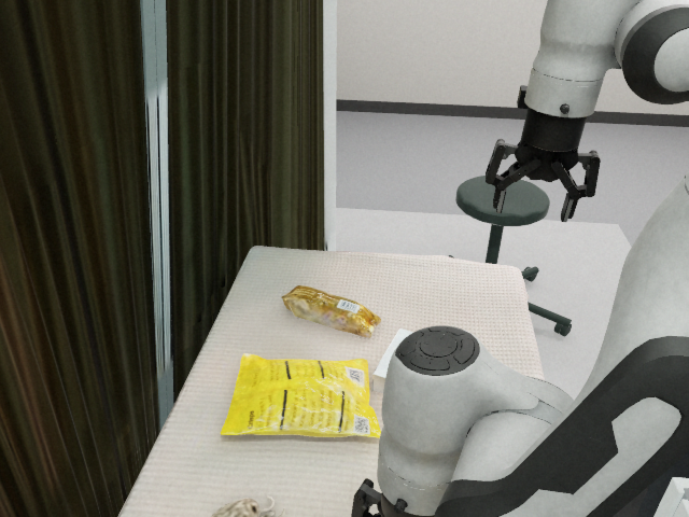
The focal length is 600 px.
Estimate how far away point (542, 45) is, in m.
0.737
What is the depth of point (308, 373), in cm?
94.7
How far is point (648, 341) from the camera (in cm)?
34.5
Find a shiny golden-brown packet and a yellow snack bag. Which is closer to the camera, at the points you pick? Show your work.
Shiny golden-brown packet: at (323, 313), depth: about 112.3 cm
Yellow snack bag: at (328, 405), depth: about 89.9 cm
Compare the depths: 89.9 < 112.3
Answer: yellow snack bag
